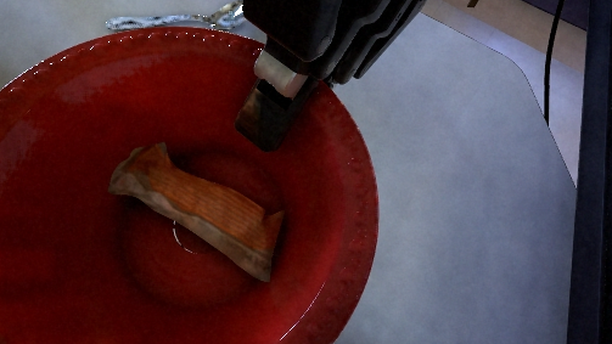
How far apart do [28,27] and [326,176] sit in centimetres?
41.2

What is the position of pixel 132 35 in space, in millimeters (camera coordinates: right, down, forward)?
(-69, -54, 127)

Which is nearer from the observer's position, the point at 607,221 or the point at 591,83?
the point at 607,221

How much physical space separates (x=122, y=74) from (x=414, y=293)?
252 mm

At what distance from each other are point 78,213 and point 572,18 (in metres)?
1.71

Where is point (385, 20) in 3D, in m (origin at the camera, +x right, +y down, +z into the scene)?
(0.031, -0.060, 0.127)

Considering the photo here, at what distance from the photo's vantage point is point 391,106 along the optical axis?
316mm

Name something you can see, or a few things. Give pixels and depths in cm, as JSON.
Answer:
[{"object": "spoon", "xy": [236, 17], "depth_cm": 34.0}]

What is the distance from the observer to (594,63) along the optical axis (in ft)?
0.95

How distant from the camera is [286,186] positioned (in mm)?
160

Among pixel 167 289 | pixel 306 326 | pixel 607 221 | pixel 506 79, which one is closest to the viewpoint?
pixel 306 326

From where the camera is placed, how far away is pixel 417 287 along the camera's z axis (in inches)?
10.38

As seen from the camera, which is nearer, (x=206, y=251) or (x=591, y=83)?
(x=206, y=251)

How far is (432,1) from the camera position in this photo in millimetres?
1289

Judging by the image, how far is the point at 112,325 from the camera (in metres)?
0.12

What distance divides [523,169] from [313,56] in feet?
0.92

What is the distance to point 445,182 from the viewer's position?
11.47 inches

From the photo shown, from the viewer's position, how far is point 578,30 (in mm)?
1244
